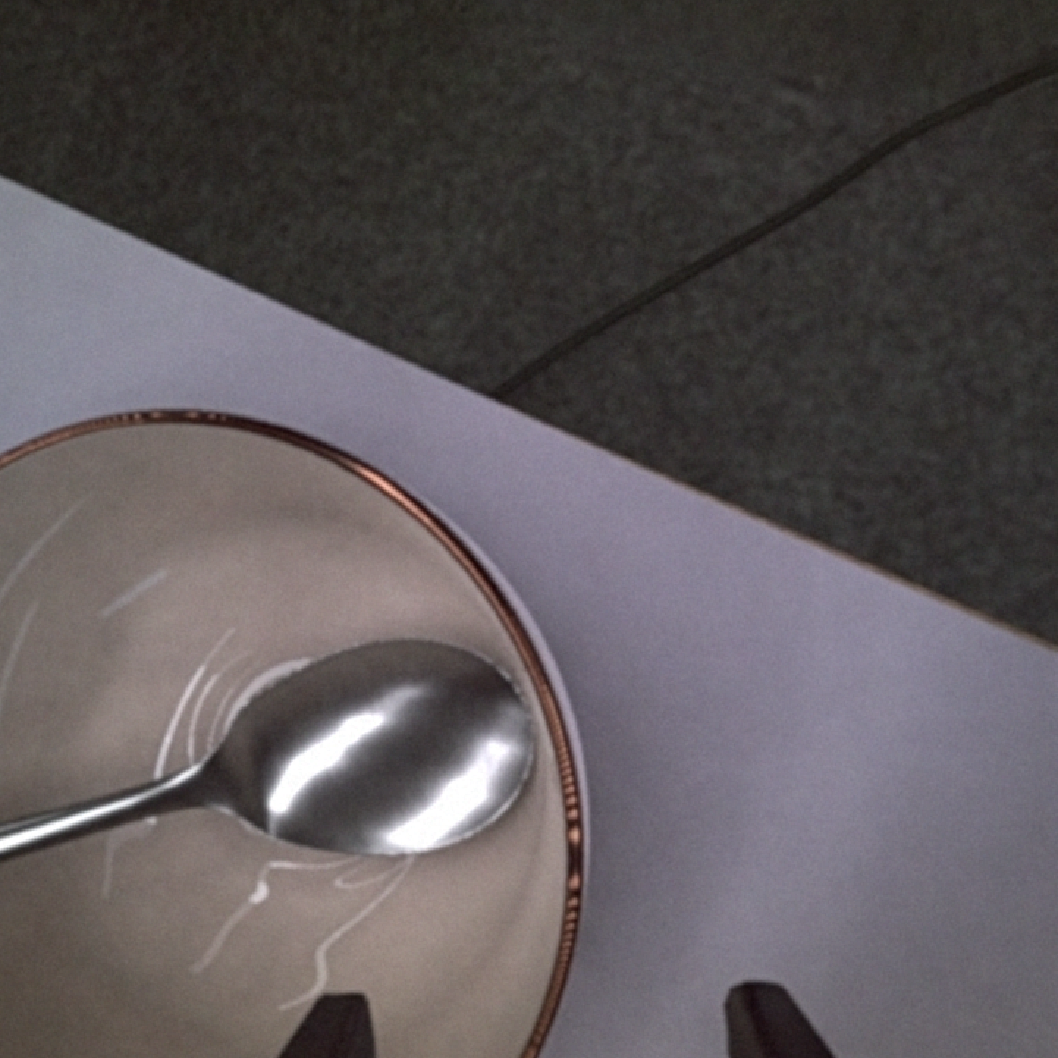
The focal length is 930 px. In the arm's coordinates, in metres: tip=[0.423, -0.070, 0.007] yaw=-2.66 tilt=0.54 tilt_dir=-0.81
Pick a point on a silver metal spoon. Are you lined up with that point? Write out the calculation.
Silver metal spoon: pixel (445, 716)
Going straight down, the gripper lands at: (570, 956)
Gap right in the picture ≈ -0.025 m
Gap up in the picture ≈ 0.024 m
Picture right, in the arm's axes = (cos(yaw), sin(yaw)) = (cos(-2.66), sin(-2.66)) = (-0.886, -0.463)
Picture up, in the arm's axes = (-sin(yaw), cos(yaw)) = (0.463, -0.886)
Move = gap right * picture right + gap up * picture up = -0.025 * (-0.886, -0.463) + 0.024 * (0.463, -0.886) = (0.033, -0.010) m
Goal = tip + move = (0.423, -0.070) + (0.033, -0.010) = (0.456, -0.080) m
Distance to move = sqrt(0.033^2 + (-0.010)^2) = 0.034 m
Lined up (within 0.02 m)? 0.034 >= 0.02, so no
